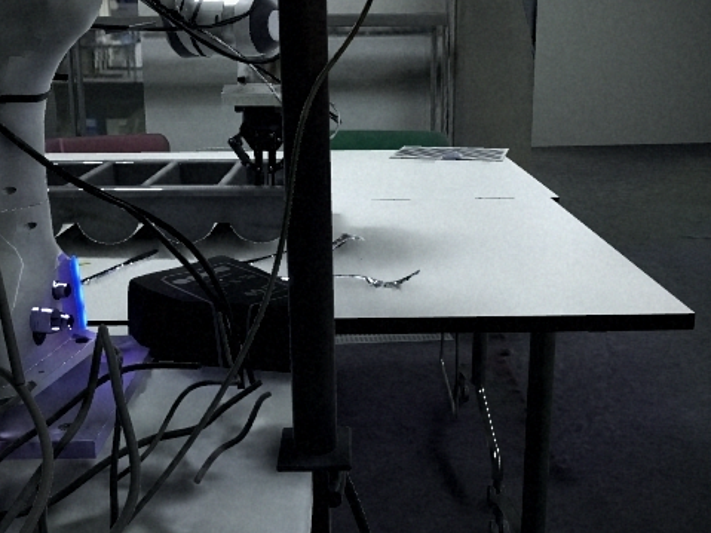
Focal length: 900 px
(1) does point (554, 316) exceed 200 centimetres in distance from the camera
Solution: No
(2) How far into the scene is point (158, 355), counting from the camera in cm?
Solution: 89.0 centimetres
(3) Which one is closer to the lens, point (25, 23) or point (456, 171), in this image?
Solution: Point (25, 23)
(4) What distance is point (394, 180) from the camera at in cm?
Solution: 205.2 centimetres
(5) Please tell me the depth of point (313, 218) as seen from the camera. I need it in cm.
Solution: 64.6 centimetres
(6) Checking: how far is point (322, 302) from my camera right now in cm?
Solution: 66.3 centimetres
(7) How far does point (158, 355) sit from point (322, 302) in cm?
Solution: 29.2 centimetres
